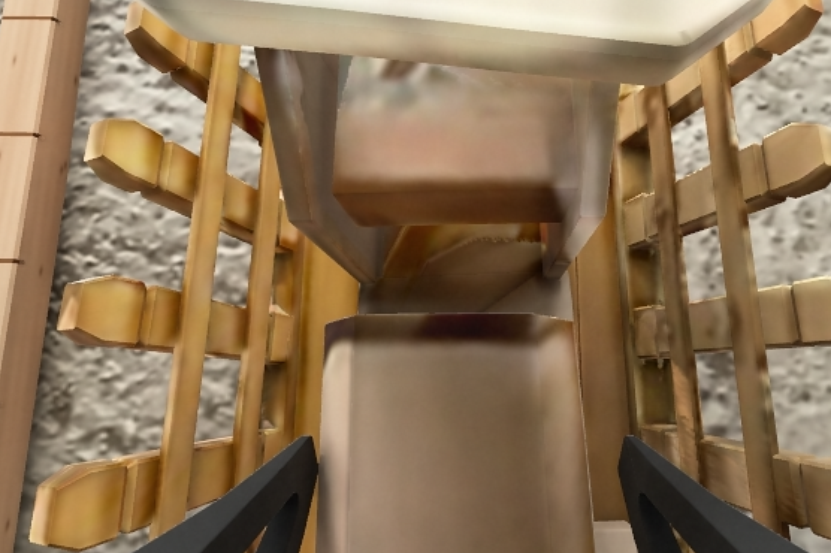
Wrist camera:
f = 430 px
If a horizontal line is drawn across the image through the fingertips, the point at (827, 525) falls below it.
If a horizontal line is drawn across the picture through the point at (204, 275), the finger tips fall below it.
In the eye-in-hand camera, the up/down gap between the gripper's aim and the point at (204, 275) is 0.03 meters up.
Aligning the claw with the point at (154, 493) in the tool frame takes 0.11 meters to the left and 0.03 meters down.
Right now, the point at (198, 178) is 0.15 meters from the gripper tips.
